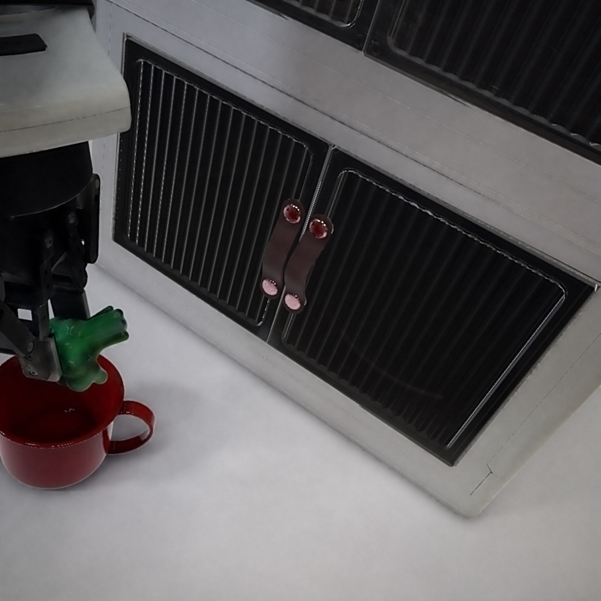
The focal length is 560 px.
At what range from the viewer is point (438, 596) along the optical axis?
432mm

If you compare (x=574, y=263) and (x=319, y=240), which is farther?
(x=319, y=240)

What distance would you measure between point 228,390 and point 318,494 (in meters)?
0.128

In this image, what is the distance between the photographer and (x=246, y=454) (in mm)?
479

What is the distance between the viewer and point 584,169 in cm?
31.4

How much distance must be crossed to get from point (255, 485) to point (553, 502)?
29.1 cm

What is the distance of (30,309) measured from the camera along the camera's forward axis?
0.307 m

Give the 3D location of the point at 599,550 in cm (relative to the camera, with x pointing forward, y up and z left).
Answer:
(50.4, -22.6, -27.0)

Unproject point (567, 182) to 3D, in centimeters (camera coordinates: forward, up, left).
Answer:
(32.2, 6.8, -15.4)

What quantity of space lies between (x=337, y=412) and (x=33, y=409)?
0.839ft

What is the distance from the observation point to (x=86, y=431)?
1.480ft

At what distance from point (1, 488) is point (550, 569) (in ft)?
1.466

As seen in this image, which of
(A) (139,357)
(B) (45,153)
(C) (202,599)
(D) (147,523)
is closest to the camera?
(B) (45,153)

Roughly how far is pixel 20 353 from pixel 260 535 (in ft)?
0.769

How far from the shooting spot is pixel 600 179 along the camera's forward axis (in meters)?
0.312

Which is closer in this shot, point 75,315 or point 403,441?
point 75,315

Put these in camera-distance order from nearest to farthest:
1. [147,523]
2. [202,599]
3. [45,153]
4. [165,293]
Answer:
[45,153] < [202,599] < [147,523] < [165,293]

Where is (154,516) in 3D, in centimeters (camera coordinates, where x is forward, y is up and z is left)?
(41.8, -16.2, 10.9)

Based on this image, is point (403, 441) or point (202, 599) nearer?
point (202, 599)

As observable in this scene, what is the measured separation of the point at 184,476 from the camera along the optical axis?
44.8 centimetres

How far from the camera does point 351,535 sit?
1.476ft

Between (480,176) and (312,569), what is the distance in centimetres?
30.8

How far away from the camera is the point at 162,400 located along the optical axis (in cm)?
49.7
